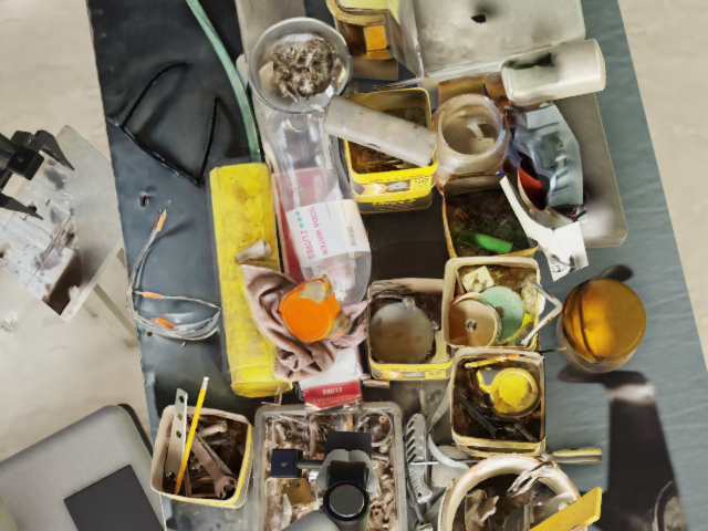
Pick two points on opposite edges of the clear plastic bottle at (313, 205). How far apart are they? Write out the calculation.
True size ≈ 10.7 cm
Edge pixels: (285, 214), (353, 194)
Size in pixels = sqrt((353 - 285)^2 + (214 - 194)^2) = 71 px
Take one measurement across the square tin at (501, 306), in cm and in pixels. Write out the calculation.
True size ≈ 14.0 cm
Edge pixels: (501, 256), (501, 348)
Size in pixels = 348 - 256 = 92 px
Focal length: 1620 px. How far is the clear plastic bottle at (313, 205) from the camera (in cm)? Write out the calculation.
Distance from the camera = focal length * true size / size in pixels = 1620 * 10.7 / 71 = 244.1 cm
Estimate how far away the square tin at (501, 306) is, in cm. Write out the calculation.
Distance from the camera = focal length * true size / size in pixels = 1620 * 14.0 / 92 = 246.5 cm
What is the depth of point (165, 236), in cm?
259.5
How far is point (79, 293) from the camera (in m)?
2.932
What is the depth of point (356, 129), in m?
2.382
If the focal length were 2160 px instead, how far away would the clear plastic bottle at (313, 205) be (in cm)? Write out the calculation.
Distance from the camera = focal length * true size / size in pixels = 2160 * 10.7 / 71 = 325.5 cm
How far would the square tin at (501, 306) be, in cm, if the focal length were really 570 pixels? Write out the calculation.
Distance from the camera = focal length * true size / size in pixels = 570 * 14.0 / 92 = 86.7 cm
